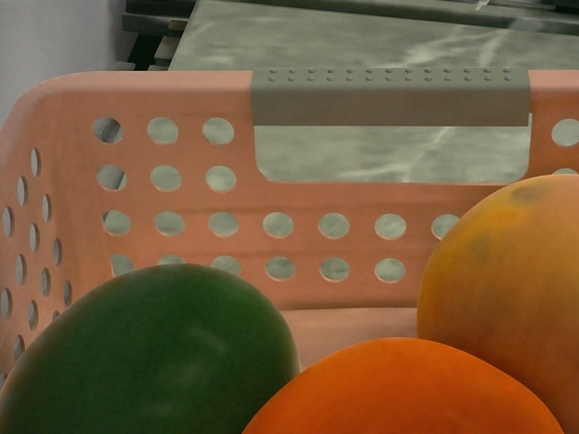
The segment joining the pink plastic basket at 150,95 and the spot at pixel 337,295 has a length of 8.6 centimeters.
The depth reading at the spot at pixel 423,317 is 31.3 centimeters.
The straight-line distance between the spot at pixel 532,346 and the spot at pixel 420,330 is 3.8 centimeters.
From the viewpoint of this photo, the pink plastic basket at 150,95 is 34.9 centimeters away.
